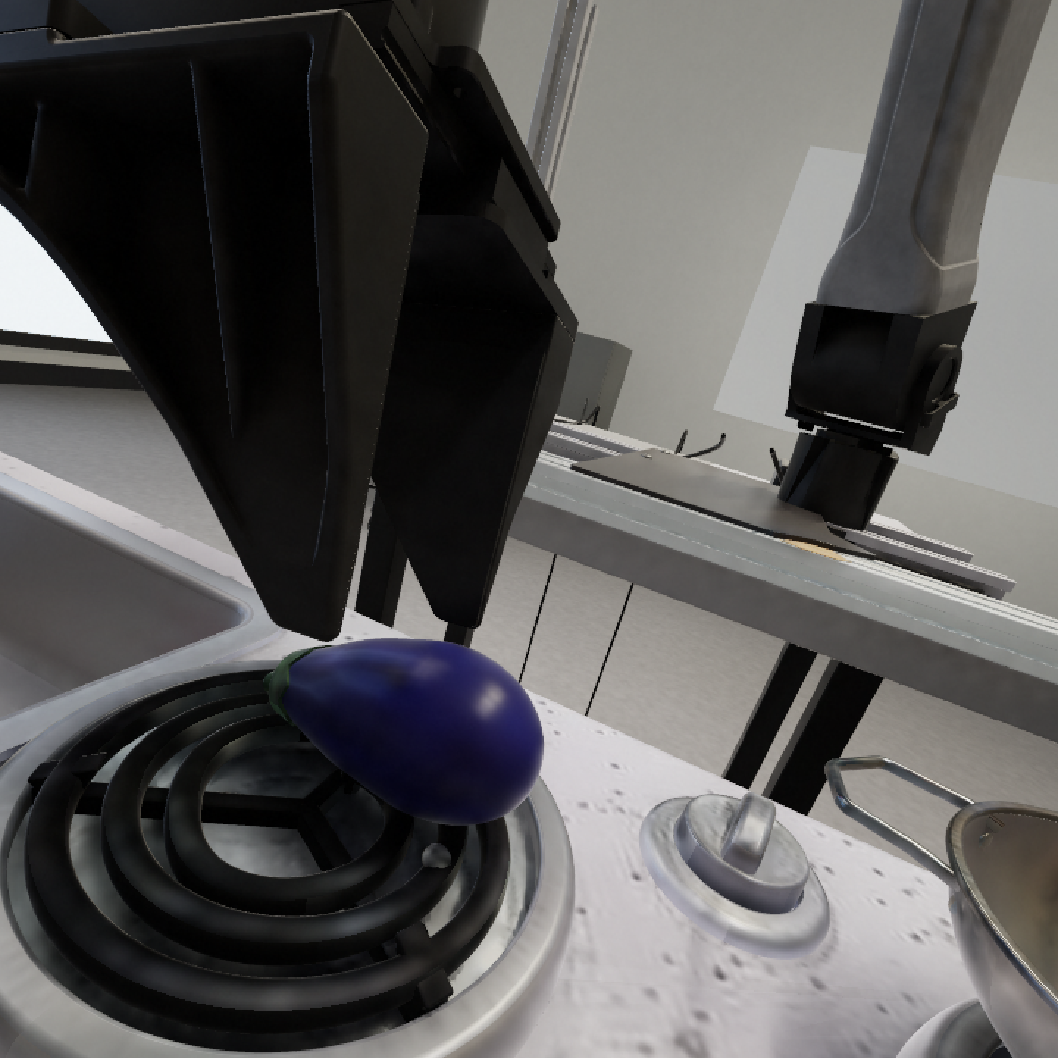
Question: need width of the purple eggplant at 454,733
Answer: Best guess: 37 millimeters.

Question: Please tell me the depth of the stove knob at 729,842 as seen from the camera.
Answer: About 165 millimeters.

